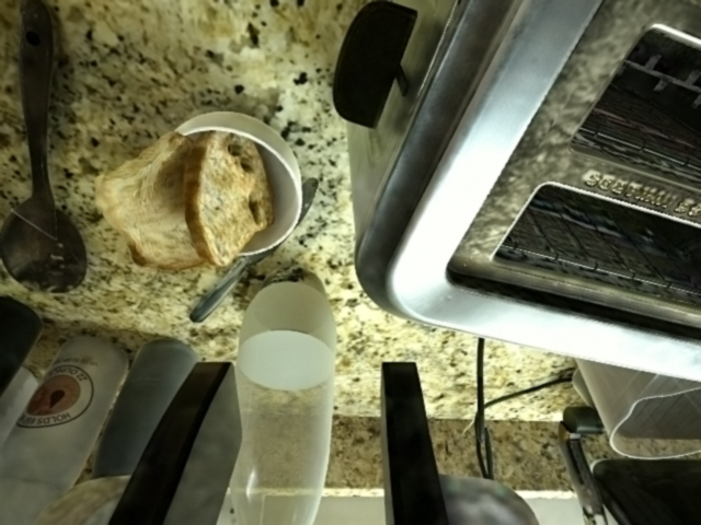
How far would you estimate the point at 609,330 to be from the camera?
7.97 inches

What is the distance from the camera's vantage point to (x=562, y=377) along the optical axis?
569mm

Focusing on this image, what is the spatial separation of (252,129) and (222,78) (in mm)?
59

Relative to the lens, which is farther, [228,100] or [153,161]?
[228,100]

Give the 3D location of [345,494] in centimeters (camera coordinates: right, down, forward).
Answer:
(-0.6, 29.0, 54.5)

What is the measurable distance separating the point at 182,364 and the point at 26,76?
0.303 metres

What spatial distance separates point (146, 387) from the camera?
0.441m

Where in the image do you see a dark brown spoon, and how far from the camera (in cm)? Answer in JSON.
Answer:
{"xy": [57, 252], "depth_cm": 40.4}

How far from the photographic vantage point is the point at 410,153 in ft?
0.496

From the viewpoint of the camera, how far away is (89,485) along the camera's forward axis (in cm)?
6.3

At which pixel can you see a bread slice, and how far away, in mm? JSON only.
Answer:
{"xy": [216, 231], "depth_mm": 292}

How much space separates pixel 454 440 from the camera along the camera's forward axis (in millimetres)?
599

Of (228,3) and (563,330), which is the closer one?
(563,330)

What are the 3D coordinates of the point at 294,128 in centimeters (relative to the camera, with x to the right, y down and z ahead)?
(-4.4, -10.5, 34.1)

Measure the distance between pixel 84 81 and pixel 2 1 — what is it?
0.060 metres

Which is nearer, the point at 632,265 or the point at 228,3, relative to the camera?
the point at 632,265

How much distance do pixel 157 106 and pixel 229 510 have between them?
0.454 meters

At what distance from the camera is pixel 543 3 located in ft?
0.379

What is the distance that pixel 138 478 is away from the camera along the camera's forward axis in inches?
2.36
